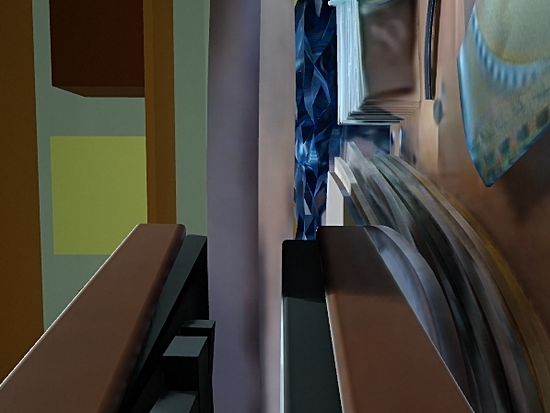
The Euclidean distance from the gripper fingertips to the black strap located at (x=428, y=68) is 308 millimetres.
